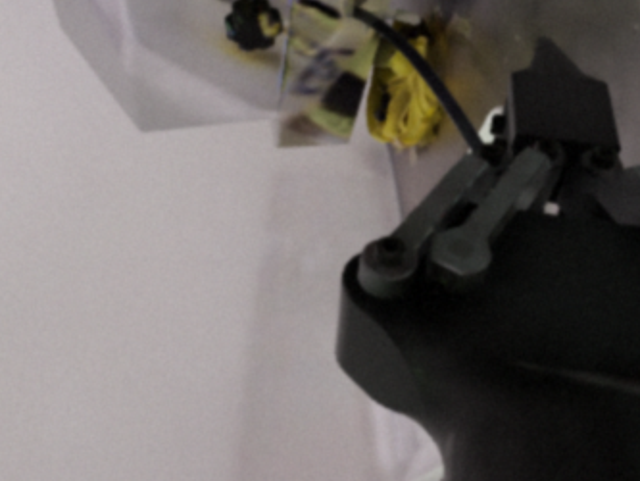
the black power cord located at (431, 81)–the spot at pixel (608, 133) distance: 25.9 cm
the black power cord located at (431, 81) distance from viewpoint: 40.6 cm
distance from camera to the spot at pixel (366, 351): 12.2 cm
distance from the spot at pixel (635, 245) to the spot at pixel (366, 351): 5.7 cm
Euclidean distance the spot at pixel (348, 118) to the spot at pixel (602, 66): 31.8 cm
camera-to-spot at pixel (602, 66) distance: 33.1 cm
